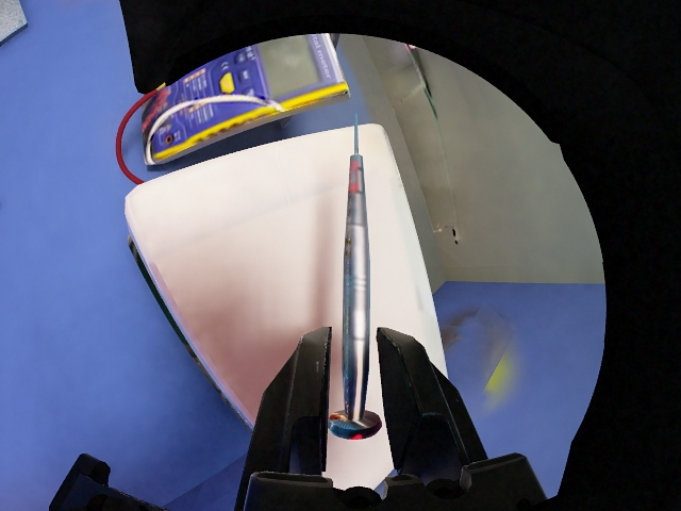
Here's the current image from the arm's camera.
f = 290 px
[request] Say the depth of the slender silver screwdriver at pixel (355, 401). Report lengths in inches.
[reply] 3.7 in.
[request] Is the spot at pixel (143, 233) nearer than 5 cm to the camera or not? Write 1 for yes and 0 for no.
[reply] 0
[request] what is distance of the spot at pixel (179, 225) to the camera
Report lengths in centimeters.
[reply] 9.3 cm.
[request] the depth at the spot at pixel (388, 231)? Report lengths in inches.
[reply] 6.6 in.
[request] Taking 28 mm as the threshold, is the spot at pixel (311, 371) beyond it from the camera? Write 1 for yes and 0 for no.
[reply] 1
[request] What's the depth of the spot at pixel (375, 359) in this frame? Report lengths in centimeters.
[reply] 15.7 cm.
